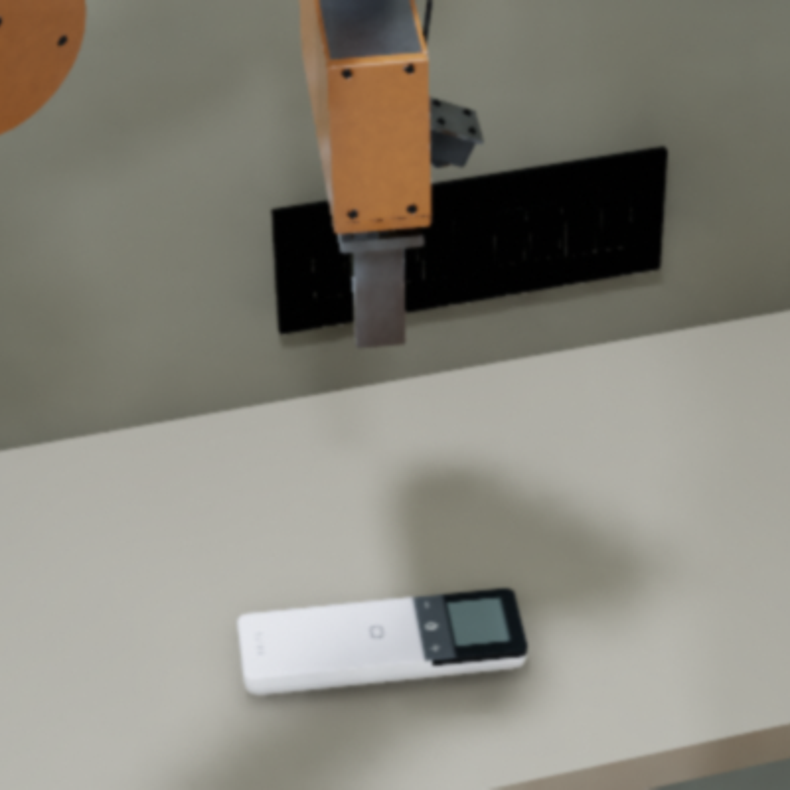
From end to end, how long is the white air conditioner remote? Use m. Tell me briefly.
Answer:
Roughly 0.17 meters at its longest.
